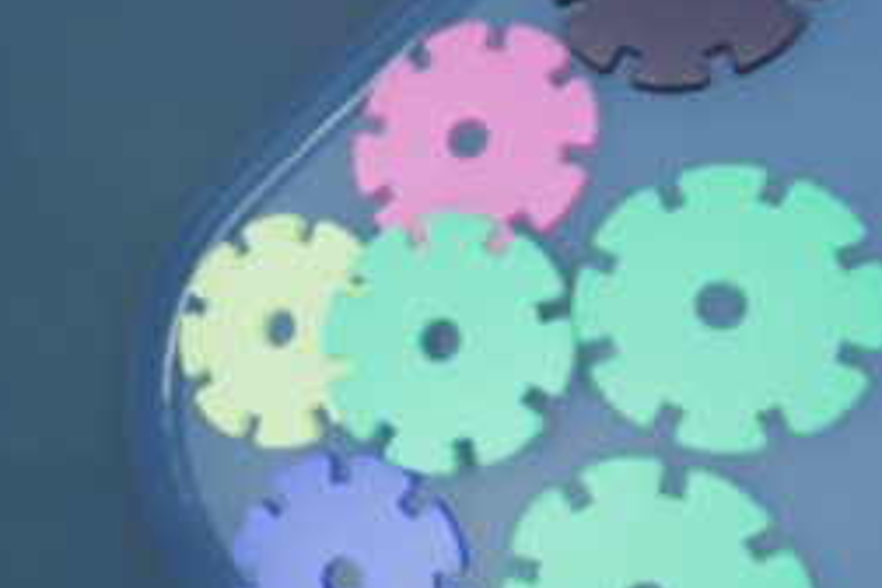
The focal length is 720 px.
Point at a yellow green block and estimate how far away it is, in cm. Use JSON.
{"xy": [218, 348], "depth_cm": 10.3}
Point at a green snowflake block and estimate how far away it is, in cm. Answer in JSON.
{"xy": [806, 267], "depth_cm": 7.9}
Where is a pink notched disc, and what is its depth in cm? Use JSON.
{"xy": [502, 190], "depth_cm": 9.2}
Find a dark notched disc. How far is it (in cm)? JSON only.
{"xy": [698, 12], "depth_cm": 8.7}
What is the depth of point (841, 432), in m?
0.077
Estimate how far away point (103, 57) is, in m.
0.083
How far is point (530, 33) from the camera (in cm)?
9.4
